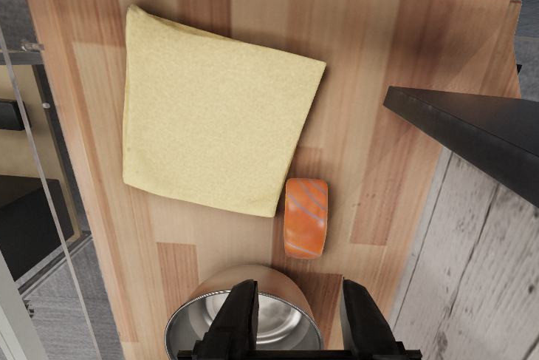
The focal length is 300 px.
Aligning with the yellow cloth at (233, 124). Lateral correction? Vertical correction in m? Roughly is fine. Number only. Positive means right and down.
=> [-0.04, -0.07]
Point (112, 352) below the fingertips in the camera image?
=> yes
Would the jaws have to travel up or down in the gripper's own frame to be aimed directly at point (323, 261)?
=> down
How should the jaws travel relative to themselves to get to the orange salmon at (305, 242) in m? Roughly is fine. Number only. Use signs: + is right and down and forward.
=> [+0.00, +0.00, +0.05]
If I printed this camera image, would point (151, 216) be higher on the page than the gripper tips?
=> yes
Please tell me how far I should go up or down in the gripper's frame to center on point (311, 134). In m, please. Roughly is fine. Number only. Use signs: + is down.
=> -0.07
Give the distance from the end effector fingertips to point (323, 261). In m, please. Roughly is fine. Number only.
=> 0.09
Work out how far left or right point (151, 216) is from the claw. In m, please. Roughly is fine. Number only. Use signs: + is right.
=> -0.11
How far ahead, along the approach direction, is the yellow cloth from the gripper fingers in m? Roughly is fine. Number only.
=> 0.07
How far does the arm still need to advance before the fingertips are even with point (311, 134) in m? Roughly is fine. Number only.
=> 0.08
